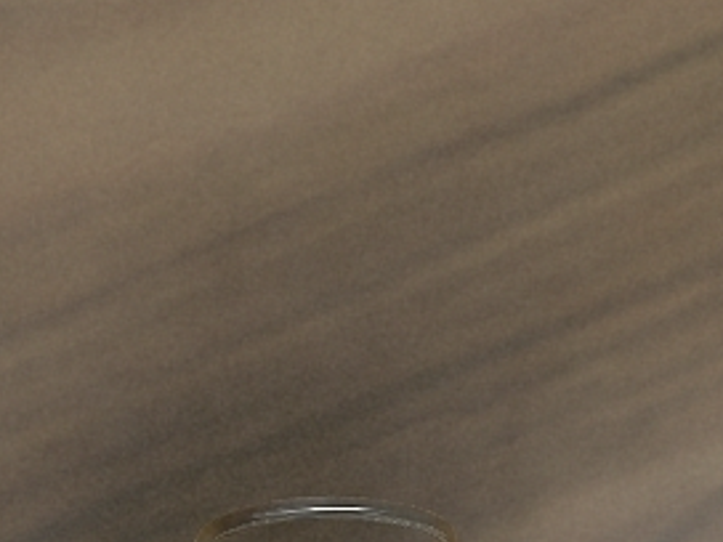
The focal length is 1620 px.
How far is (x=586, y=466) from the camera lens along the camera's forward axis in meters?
0.19

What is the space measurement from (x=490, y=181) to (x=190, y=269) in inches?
1.52

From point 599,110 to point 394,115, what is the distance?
25 mm

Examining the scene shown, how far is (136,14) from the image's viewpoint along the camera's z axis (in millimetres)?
209

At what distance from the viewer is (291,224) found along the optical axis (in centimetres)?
20.2

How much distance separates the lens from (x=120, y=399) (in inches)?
7.81

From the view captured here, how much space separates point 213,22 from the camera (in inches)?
8.19

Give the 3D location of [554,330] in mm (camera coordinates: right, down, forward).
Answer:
(23, 7, 196)

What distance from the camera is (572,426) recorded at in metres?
0.19

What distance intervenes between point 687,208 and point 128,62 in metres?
0.07

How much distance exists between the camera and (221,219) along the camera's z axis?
20.2cm

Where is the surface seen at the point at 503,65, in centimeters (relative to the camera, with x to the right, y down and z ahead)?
(1.8, -2.6, 20.4)

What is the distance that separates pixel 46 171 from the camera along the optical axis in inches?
8.09

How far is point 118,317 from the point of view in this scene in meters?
0.20

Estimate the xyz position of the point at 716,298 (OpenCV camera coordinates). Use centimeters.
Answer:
(4.3, 0.3, 19.5)
